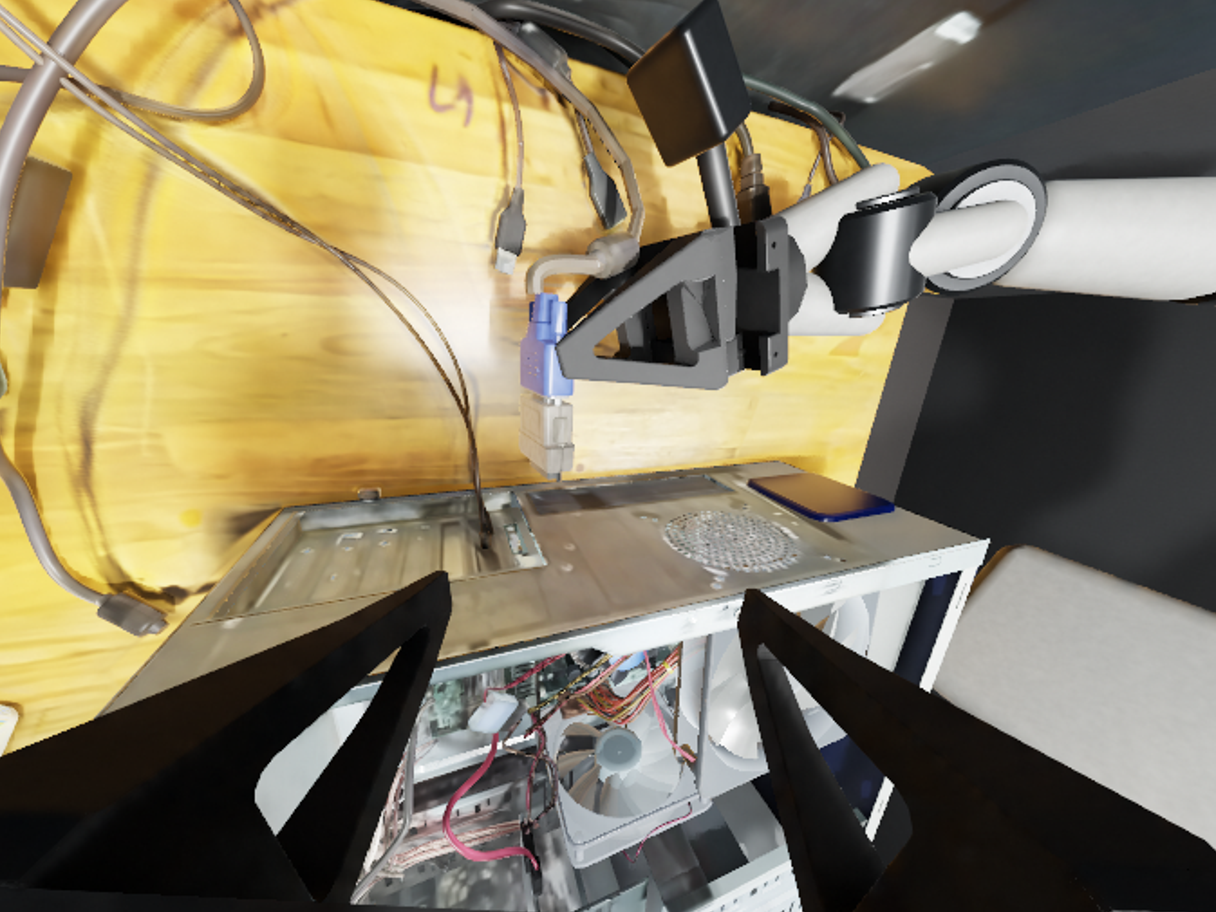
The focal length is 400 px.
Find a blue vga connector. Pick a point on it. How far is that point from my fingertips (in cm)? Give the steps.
Where the fingertips would meet: pixel (596, 601), depth: about 11.4 cm
Blue vga connector: pixel (546, 401), depth: about 18.2 cm
Forward = object depth - fingertip depth = 18.2 - 11.4 = 6.8 cm
Right of the fingertips: about -2.4 cm
Down from the fingertips: about -6.9 cm
Straight-line distance = sqrt(forward^2 + right^2 + down^2) = sqrt(6.8^2 + (-2.4)^2 + (-6.9)^2) = 10.0 cm
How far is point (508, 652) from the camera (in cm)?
15.1
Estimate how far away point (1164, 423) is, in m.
1.098
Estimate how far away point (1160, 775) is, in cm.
27.5
